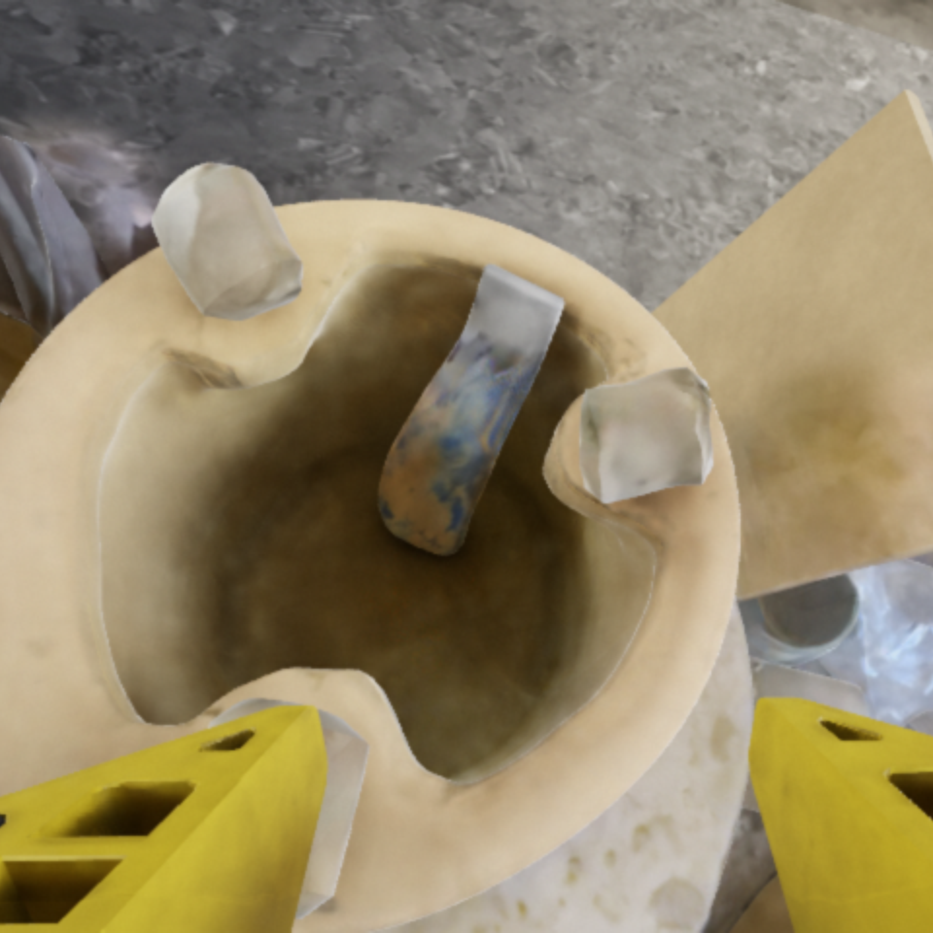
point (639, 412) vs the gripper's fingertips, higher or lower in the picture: higher
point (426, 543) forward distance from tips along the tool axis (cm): 27.0
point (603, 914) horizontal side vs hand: right
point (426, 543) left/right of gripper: left
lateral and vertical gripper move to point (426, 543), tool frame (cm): 6.0 to the left / 13.0 down
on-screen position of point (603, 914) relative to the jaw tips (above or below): below
